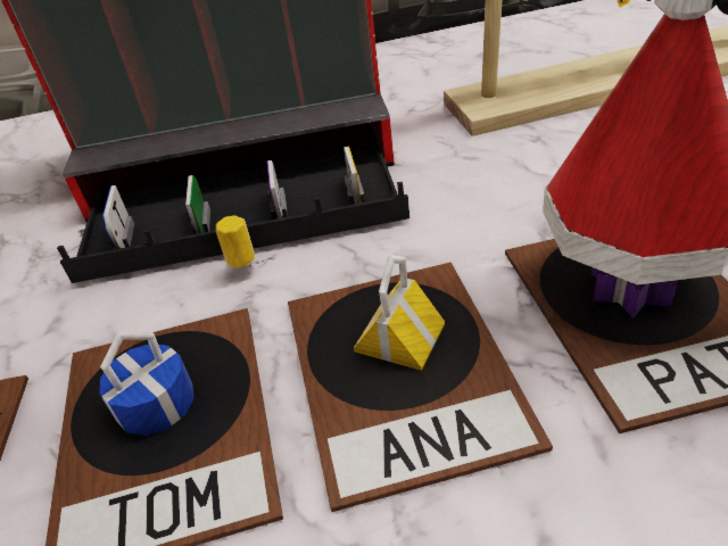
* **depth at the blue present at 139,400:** 33.9 cm
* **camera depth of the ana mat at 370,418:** 34.5 cm
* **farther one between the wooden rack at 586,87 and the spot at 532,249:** the wooden rack at 586,87
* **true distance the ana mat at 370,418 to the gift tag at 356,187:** 19.5 cm
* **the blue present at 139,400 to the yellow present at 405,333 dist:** 15.0 cm
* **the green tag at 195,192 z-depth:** 48.5 cm
